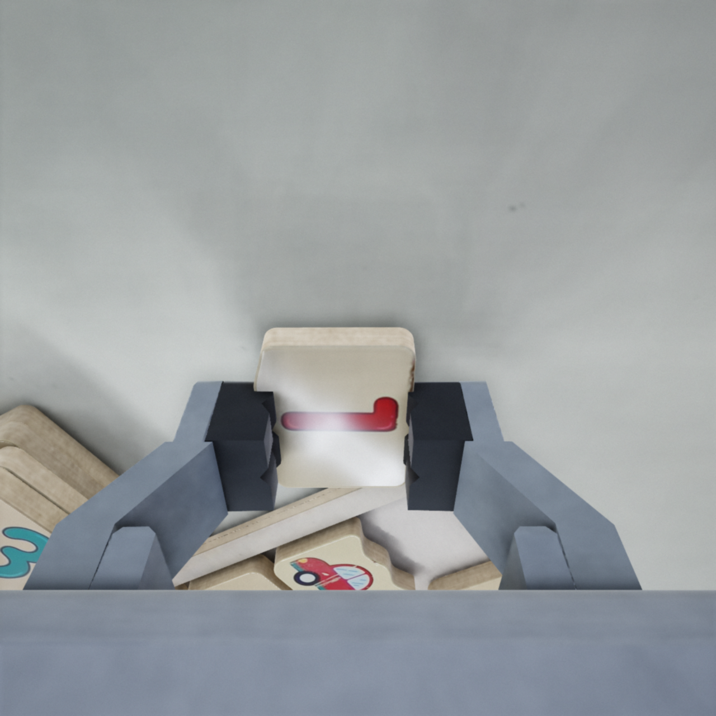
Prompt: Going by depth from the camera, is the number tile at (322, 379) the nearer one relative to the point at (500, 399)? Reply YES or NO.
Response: YES.

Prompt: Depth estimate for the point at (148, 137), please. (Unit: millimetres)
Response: 92 millimeters.

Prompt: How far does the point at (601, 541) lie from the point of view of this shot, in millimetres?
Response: 73 millimeters.

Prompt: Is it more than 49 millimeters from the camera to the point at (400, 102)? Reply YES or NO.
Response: YES.

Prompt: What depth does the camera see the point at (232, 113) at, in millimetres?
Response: 90 millimeters.

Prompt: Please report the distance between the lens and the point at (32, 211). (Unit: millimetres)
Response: 100 millimeters.

